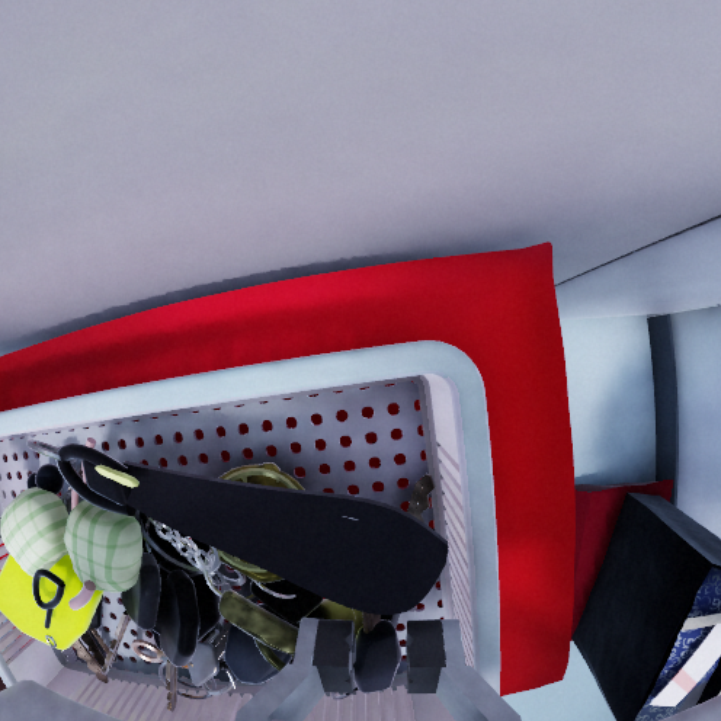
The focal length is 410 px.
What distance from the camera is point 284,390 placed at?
98 millimetres

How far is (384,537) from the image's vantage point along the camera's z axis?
0.096 metres

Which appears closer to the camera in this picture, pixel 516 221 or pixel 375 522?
pixel 375 522

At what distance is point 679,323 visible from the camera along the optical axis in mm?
638

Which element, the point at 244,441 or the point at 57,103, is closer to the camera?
the point at 57,103

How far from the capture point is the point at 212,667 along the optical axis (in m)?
0.125

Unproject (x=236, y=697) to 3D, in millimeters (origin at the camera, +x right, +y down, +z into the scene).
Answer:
(-61, 152, 135)

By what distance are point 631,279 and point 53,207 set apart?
35.4 centimetres

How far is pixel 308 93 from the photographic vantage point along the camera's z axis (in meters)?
0.061

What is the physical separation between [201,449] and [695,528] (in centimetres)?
72.8

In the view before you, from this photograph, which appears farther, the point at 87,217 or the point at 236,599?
the point at 236,599

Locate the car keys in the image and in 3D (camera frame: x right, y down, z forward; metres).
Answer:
[170, 611], at (-0.071, 0.089, 0.117)

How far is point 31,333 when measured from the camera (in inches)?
7.24

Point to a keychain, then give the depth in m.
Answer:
[316,531], 0.097 m

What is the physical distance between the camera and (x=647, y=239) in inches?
6.24

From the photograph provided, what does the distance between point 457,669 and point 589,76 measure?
132mm

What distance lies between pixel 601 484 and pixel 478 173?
85.2 centimetres

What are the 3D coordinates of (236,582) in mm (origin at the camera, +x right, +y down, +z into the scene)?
(-47, 80, 128)

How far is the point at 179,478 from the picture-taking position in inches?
4.15
